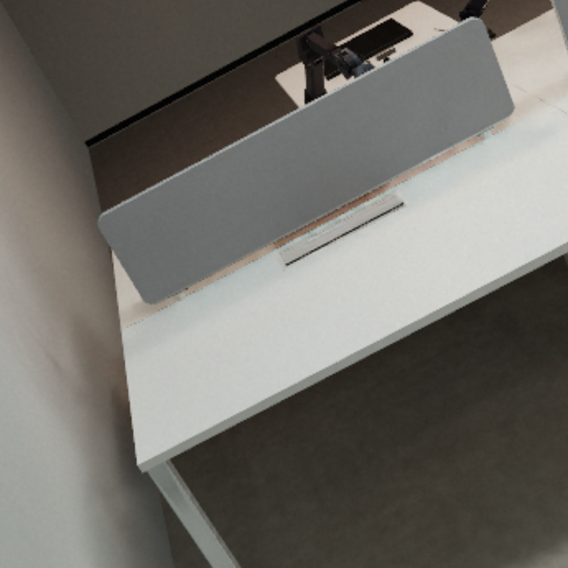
Query: Estimate how far pixel <422, 465> lies from the cable hatch seen at <300, 247> in the physical scene. Use meters.
Result: Around 0.77 metres
Query: Estimate how far pixel <279, 338> lies from pixel <305, 208> in the physical scene. Use meters.
Result: Around 0.53 metres
Query: Estimate how far pixel <391, 374> lies from pixel <409, 175> in the physical scene. Use meters.
Result: Around 0.85 metres
Query: Estimate how far pixel <438, 292> lies from pixel <372, 53> in the physical scene. Use meters.
Result: Around 1.82 metres
